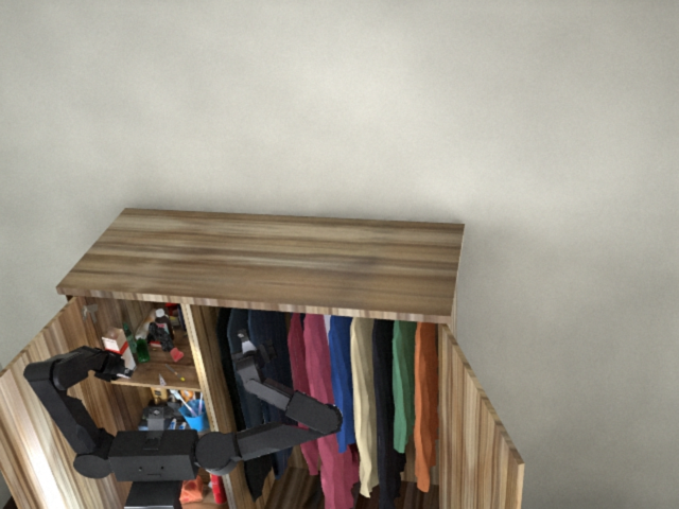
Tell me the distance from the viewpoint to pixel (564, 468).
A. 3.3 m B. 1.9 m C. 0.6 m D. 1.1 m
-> A.
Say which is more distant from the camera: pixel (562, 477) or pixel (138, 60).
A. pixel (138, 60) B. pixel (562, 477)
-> B.
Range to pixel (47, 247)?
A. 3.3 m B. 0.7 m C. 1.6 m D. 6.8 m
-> A.
